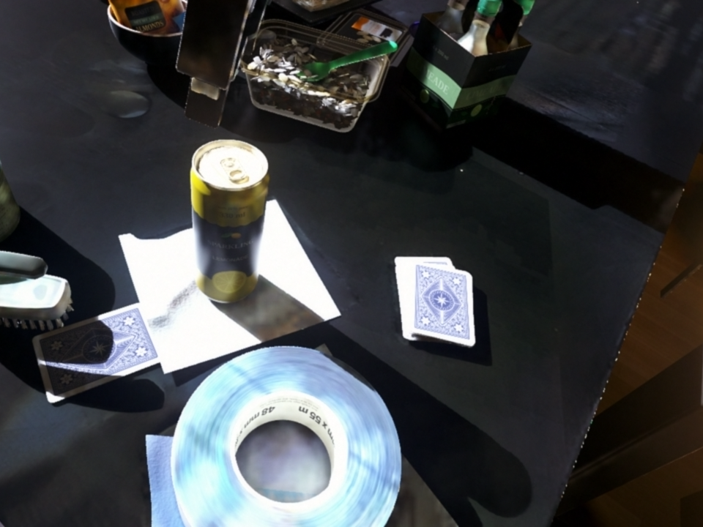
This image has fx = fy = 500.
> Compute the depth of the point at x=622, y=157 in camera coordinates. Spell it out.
Thirty inches.
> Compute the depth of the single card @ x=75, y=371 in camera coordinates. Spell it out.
Fifteen inches.
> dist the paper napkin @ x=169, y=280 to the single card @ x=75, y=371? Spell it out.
Four inches.
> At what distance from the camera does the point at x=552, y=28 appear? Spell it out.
Forty inches.
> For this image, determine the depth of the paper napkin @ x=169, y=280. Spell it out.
Eighteen inches.
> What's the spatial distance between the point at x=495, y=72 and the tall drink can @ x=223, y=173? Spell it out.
Eighteen inches.
